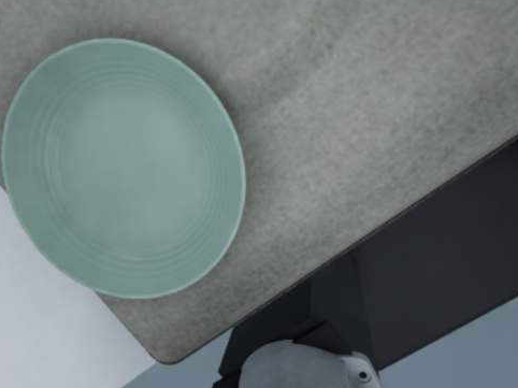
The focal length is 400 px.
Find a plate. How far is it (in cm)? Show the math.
Position in the image: (148, 140)
Opposite edges: (29, 74), (218, 262)
Size in the image = sqrt((218 - 29)**2 + (262 - 74)**2) = 267 px
Physical size ~ 19.5 cm
Distance from the camera = focal length * physical size / size in the image = 400 * 19.5 / 267 = 29.2 cm
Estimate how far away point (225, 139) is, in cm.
27.9
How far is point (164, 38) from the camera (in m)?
0.296
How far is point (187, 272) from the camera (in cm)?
30.7
